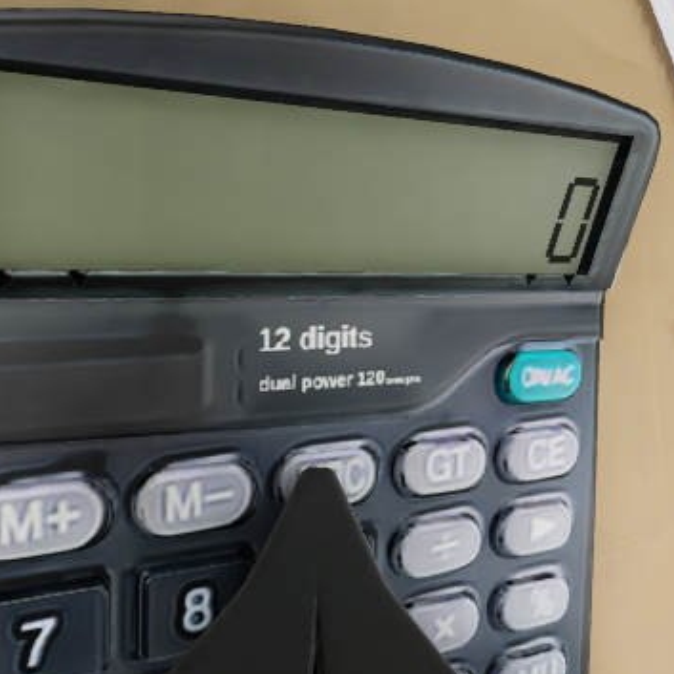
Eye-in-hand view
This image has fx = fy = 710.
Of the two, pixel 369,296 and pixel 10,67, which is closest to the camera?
pixel 10,67
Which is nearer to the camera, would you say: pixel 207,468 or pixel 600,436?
pixel 207,468
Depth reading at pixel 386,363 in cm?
12 centimetres
